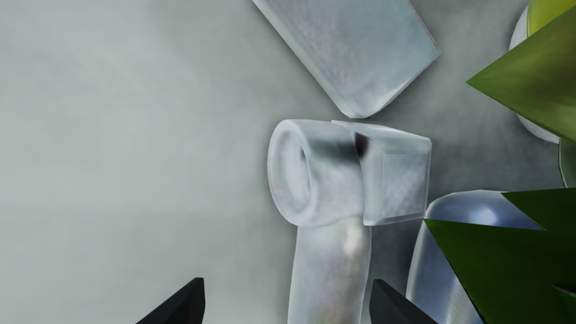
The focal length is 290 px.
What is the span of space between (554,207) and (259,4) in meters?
0.145

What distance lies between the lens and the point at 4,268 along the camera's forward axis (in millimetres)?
138

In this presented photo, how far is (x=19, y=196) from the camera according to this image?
0.441 feet

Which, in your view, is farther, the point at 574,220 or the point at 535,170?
the point at 535,170

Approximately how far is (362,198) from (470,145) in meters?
0.115

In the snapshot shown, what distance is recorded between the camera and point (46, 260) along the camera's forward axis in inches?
5.57

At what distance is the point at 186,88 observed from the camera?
145 millimetres

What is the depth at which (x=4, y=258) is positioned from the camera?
13.7cm

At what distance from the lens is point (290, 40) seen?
0.143 meters

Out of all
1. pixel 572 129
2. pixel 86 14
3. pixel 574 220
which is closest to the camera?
pixel 572 129

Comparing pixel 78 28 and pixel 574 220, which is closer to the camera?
pixel 574 220

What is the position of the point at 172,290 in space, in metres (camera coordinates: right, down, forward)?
(-0.063, 0.070, 0.159)

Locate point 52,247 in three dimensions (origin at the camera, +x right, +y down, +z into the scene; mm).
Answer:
(-114, 41, 141)

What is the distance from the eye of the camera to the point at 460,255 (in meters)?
0.049

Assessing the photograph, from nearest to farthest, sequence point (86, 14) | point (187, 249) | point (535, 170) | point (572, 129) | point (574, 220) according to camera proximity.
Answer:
point (572, 129)
point (574, 220)
point (86, 14)
point (187, 249)
point (535, 170)

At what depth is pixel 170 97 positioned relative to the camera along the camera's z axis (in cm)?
14.4

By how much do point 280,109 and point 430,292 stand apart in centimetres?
14.0

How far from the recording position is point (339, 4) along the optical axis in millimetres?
137

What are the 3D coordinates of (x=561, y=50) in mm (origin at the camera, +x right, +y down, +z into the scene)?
(66, -27, 71)

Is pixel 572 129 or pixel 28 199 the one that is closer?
pixel 572 129

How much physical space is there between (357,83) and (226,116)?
68mm

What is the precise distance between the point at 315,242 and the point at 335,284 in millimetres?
22

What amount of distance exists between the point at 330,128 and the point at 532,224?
0.107 meters
